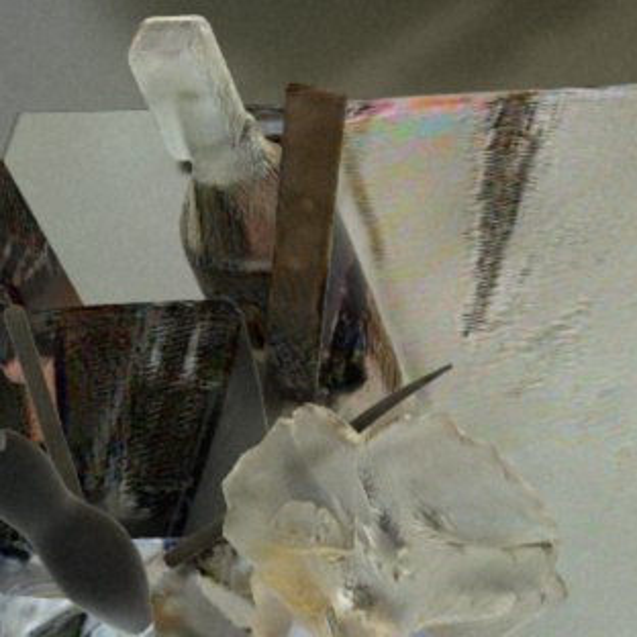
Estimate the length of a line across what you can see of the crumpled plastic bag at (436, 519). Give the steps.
Physical size ≈ 10.5 cm
Endpoints: (224, 519), (553, 519)
Size in pixels = 553 − 224 = 329 px
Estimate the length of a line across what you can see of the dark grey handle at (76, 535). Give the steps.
Physical size ≈ 2.6 cm
Endpoints: (43, 563), (105, 512)
Size in pixels = √((105 − 43)² + (563 − 512)²) = 80 px
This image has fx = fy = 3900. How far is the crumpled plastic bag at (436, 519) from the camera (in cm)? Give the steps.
Depth = focal length × physical size ÷ size in pixels = 3900 × 10.5 ÷ 329 = 124.5 cm
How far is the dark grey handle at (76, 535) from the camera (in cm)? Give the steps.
Depth = focal length × physical size ÷ size in pixels = 3900 × 2.6 ÷ 80 = 126.8 cm
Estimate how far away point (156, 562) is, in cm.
132.5
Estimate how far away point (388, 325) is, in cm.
161.3
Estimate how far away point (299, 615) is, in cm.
123.2
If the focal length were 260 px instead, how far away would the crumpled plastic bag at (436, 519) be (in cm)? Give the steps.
Depth = focal length × physical size ÷ size in pixels = 260 × 10.5 ÷ 329 = 8.3 cm
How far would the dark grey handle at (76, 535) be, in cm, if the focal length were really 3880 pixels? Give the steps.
Depth = focal length × physical size ÷ size in pixels = 3880 × 2.6 ÷ 80 = 126.1 cm
